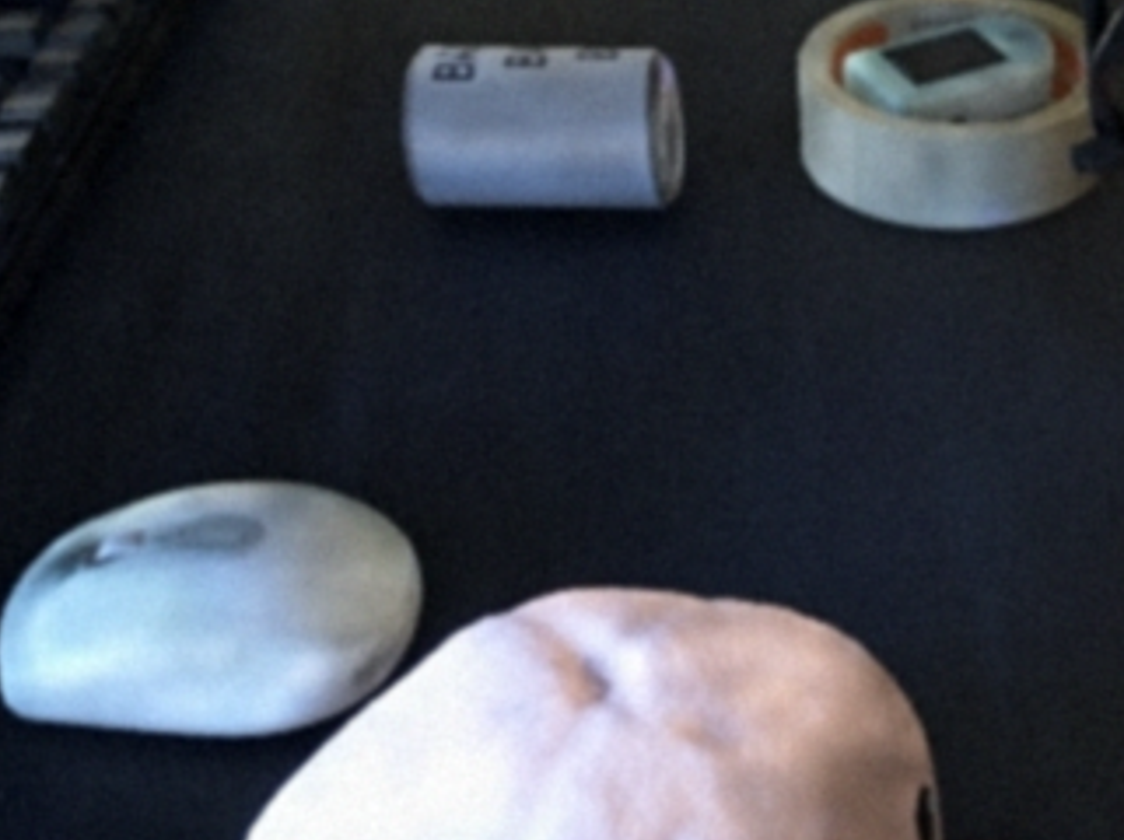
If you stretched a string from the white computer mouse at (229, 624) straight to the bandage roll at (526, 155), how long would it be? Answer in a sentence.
The bandage roll at (526, 155) lies at a distance from the white computer mouse at (229, 624) of about 20.2 centimeters.

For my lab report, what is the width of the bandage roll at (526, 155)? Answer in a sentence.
From the image, the width of the bandage roll at (526, 155) is estimated at 4.5 centimeters.

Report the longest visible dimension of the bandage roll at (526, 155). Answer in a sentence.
The longest visible dimension of the bandage roll at (526, 155) is 8.3 centimeters.

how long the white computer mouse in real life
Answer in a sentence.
Taking its longest dimension, the white computer mouse measures about 9.3 centimeters.

